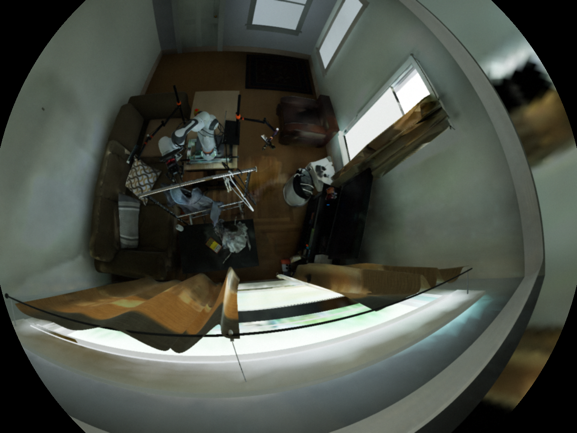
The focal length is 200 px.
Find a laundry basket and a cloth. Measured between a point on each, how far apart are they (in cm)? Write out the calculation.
Laundry basket: at (301, 192), depth ≈ 266.0 cm
Cloth: at (232, 240), depth ≈ 219.1 cm
Difference in the image plane ≈ 97.7 cm
Depth difference = 266.0 - 219.1 = 46.9 cm
Total distance = √(difference in the image plane² + depth difference²) = √(97.7² + 46.9²) = 108.4 cm
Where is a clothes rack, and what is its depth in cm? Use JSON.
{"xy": [192, 216], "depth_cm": 254.5}
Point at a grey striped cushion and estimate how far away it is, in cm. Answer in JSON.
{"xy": [131, 240], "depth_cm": 184.2}
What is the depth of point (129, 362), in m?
0.355
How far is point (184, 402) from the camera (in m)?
0.302
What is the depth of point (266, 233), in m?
2.846
